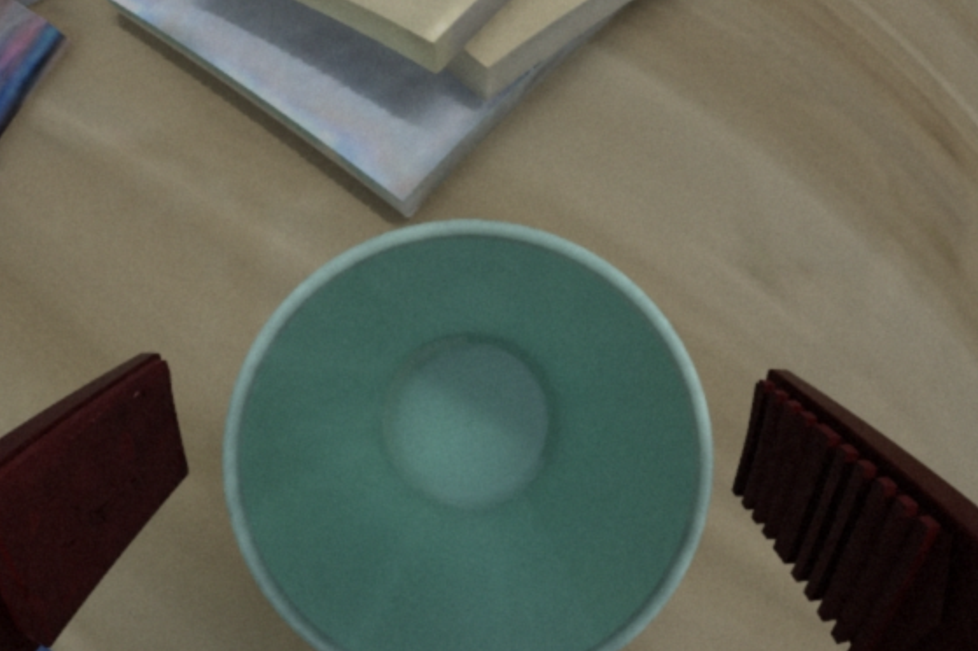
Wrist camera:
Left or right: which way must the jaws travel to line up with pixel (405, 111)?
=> left
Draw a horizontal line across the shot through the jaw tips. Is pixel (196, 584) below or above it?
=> below
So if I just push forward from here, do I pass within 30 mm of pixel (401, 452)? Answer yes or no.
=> no
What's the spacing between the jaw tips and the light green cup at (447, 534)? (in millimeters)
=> 81
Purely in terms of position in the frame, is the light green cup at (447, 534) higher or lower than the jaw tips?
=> lower
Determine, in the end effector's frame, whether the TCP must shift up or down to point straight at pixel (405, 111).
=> up
